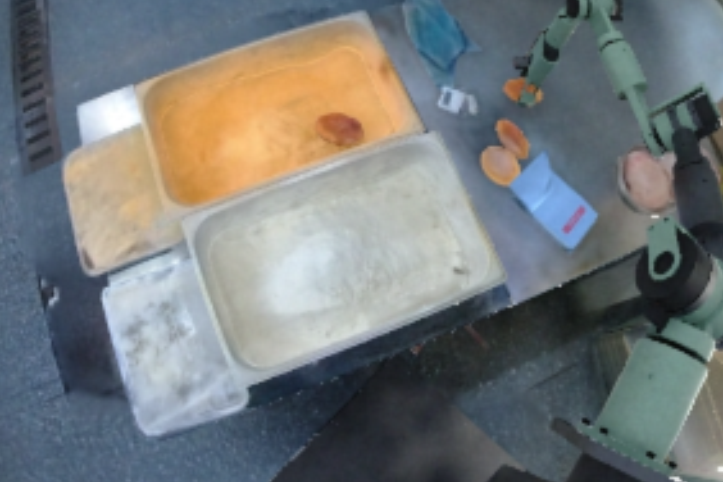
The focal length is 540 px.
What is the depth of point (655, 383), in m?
0.512
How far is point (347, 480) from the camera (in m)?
1.363
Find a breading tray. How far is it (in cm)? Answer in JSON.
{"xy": [249, 108], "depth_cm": 111.9}
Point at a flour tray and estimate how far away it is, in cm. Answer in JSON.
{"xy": [308, 239], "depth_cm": 105.2}
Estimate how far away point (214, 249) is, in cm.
101.2
